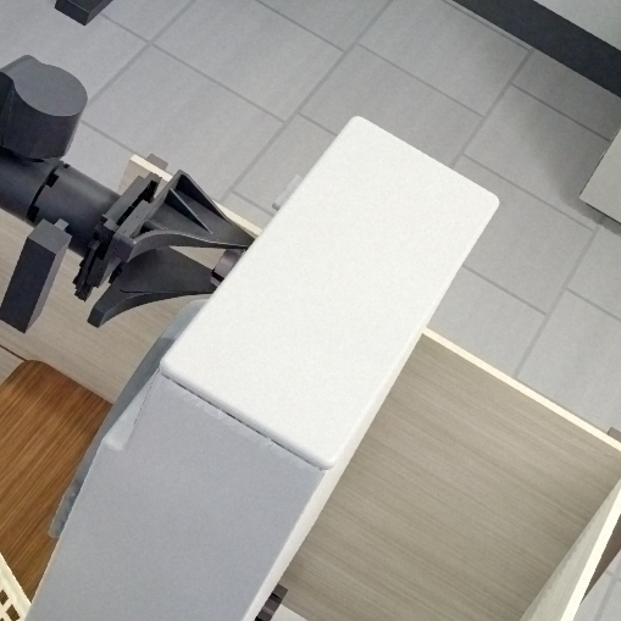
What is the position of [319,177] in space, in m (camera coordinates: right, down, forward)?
(0.007, -0.106, 1.656)

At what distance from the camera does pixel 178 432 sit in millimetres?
1479

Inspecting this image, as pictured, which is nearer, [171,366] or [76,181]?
[171,366]

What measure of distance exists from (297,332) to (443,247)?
7.32 inches

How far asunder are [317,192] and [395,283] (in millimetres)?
104

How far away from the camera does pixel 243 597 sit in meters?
1.549

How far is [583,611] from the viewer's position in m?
3.330

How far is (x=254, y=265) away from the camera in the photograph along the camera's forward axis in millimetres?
1556

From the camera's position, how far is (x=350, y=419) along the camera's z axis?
1.479 meters

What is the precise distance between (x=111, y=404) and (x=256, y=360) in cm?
61.1

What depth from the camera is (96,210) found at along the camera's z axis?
1577mm

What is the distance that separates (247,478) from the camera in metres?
1.478

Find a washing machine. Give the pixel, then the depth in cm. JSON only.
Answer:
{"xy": [295, 373], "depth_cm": 149.1}

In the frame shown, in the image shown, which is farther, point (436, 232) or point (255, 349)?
point (436, 232)

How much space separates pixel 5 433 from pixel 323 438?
0.622 metres

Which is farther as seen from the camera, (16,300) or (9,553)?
(9,553)

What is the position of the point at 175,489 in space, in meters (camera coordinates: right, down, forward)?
(-0.099, 0.131, 1.514)

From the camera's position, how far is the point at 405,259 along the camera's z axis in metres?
1.624
